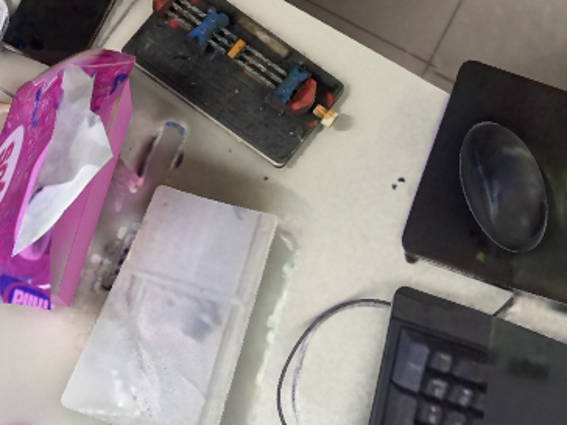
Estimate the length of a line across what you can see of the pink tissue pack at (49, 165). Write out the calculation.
Real size ≈ 19.7 cm
Edge pixels: (5, 303), (87, 50)
Apparent size = √((87 − 5)² + (303 − 50)²) = 266 px
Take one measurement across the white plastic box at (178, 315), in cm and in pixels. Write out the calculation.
Real size ≈ 10.6 cm
Edge pixels: (109, 295), (244, 334)
Apparent size = √((244 − 109)² + (334 − 295)²) = 141 px
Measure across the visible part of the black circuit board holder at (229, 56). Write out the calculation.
Real size ≈ 16.6 cm
Edge pixels: (152, 13), (314, 129)
Apparent size = √((314 − 152)² + (129 − 13)²) = 199 px
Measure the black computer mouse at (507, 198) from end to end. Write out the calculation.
Real size ≈ 11.3 cm
Edge pixels: (482, 123), (524, 250)
Apparent size = √((524 − 482)² + (250 − 123)²) = 134 px
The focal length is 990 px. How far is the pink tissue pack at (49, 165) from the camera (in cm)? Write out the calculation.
Depth = focal length × real size ÷ apparent size = 990 × 19.7 ÷ 266 = 73.3 cm
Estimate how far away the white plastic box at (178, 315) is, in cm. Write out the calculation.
Depth = focal length × real size ÷ apparent size = 990 × 10.6 ÷ 141 = 74.4 cm
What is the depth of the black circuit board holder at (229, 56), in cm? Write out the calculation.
Depth = focal length × real size ÷ apparent size = 990 × 16.6 ÷ 199 = 82.6 cm
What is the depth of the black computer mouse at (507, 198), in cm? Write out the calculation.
Depth = focal length × real size ÷ apparent size = 990 × 11.3 ÷ 134 = 83.5 cm
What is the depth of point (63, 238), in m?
0.71
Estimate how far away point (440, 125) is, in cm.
85.0
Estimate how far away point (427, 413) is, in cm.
77.5
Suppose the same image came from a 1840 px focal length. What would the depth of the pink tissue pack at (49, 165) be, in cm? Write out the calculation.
Depth = focal length × real size ÷ apparent size = 1840 × 19.7 ÷ 266 = 136.3 cm
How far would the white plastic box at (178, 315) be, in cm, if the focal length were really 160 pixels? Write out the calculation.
Depth = focal length × real size ÷ apparent size = 160 × 10.6 ÷ 141 = 12.0 cm
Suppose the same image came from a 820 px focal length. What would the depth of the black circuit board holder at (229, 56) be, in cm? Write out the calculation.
Depth = focal length × real size ÷ apparent size = 820 × 16.6 ÷ 199 = 68.4 cm
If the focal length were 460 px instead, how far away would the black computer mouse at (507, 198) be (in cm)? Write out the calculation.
Depth = focal length × real size ÷ apparent size = 460 × 11.3 ÷ 134 = 38.8 cm
